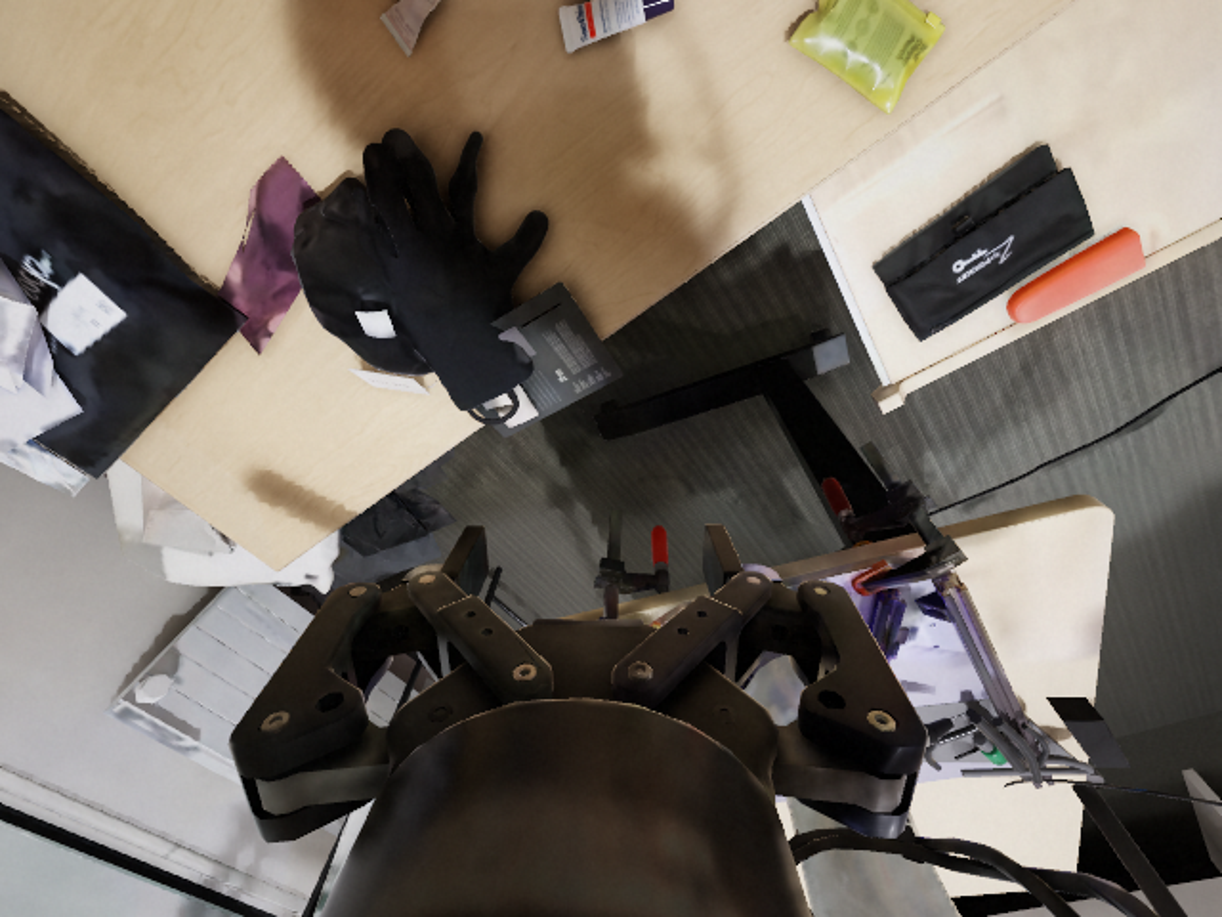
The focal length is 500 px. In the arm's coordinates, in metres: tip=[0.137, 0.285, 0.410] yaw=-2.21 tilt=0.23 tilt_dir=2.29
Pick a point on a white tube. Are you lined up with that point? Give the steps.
White tube: pixel (579, 20)
Where the gripper would land: (621, 316)
Error right in the image ≈ -0.034 m
Error up in the image ≈ 0.223 m
Image right, in the arm's axes = (cos(yaw), sin(yaw)) = (cos(-2.21), sin(-2.21)) = (-0.597, -0.803)
Image up, in the arm's axes = (-sin(yaw), cos(yaw)) = (0.803, -0.597)
Move = error right × image right + error up × image up = -0.034 × (-0.597, -0.803) + 0.223 × (0.803, -0.597) = (0.199, -0.106) m
New position = tip + move = (0.137, 0.285) + (0.199, -0.106) = (0.336, 0.179) m
Length of the move = √(0.199² + (-0.106)²) = 0.225 m
Lined up (within 0.02 m)? 0.225 ≥ 0.02, so no
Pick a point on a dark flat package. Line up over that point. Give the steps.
Dark flat package: pixel (558, 383)
Where the gripper would land: (621, 316)
Error right in the image ≈ -0.066 m
Error up in the image ≈ -0.072 m
Image right, in the arm's axes = (cos(yaw), sin(yaw)) = (cos(-2.21), sin(-2.21)) = (-0.597, -0.803)
Image up, in the arm's axes = (-sin(yaw), cos(yaw)) = (0.803, -0.597)
Move = error right × image right + error up × image up = -0.066 × (-0.597, -0.803) + (-0.072) × (0.803, -0.597) = (-0.018, 0.096) m
New position = tip + move = (0.137, 0.285) + (-0.018, 0.096) = (0.119, 0.381) m
Length of the move = √((-0.018)² + 0.096²) = 0.098 m
Lined up to begin with (within 0.02 m)? 0.098 ≥ 0.02, so no
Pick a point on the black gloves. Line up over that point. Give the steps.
Black gloves: pixel (428, 312)
Where the gripper would land: (621, 316)
Error right in the image ≈ -0.171 m
Error up in the image ≈ 0.017 m
Image right, in the arm's axes = (cos(yaw), sin(yaw)) = (cos(-2.21), sin(-2.21)) = (-0.597, -0.803)
Image up, in the arm's axes = (-sin(yaw), cos(yaw)) = (0.803, -0.597)
Move = error right × image right + error up × image up = -0.171 × (-0.597, -0.803) + 0.017 × (0.803, -0.597) = (0.116, 0.127) m
New position = tip + move = (0.137, 0.285) + (0.116, 0.127) = (0.253, 0.412) m
Length of the move = √(0.116² + 0.127²) = 0.172 m
Lined up to begin with (within 0.02 m)? 0.172 ≥ 0.02, so no
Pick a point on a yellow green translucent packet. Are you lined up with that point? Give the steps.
Yellow green translucent packet: pixel (881, 67)
Where the gripper would land: (621, 316)
Error right in the image ≈ 0.189 m
Error up in the image ≈ 0.192 m
Image right, in the arm's axes = (cos(yaw), sin(yaw)) = (cos(-2.21), sin(-2.21)) = (-0.597, -0.803)
Image up, in the arm's axes = (-sin(yaw), cos(yaw)) = (0.803, -0.597)
Move = error right × image right + error up × image up = 0.189 × (-0.597, -0.803) + 0.192 × (0.803, -0.597) = (0.041, -0.266) m
New position = tip + move = (0.137, 0.285) + (0.041, -0.266) = (0.178, 0.019) m
Length of the move = √(0.041² + (-0.266)²) = 0.269 m
Lined up (within 0.02 m)? 0.269 ≥ 0.02, so no
